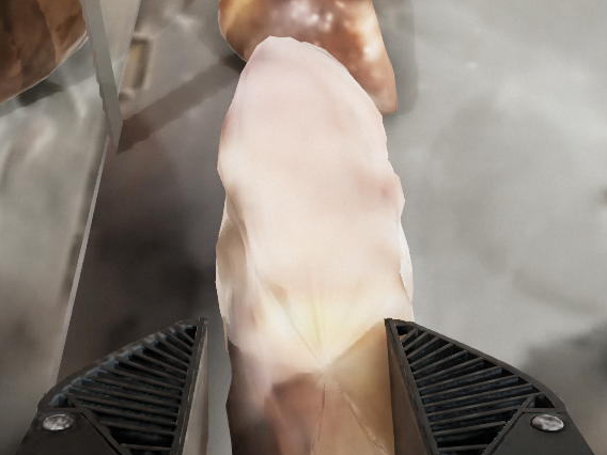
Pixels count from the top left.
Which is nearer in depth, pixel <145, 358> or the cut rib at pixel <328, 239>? Pixel <145, 358> is closest.
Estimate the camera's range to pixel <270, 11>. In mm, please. It's about 331 millimetres away.
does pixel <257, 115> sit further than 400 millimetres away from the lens no
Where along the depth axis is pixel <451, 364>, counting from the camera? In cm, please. 17.3 centimetres or so.
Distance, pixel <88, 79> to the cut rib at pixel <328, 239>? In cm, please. approx 17.1 centimetres
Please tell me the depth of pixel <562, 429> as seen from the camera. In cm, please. Close to 14.7 centimetres.
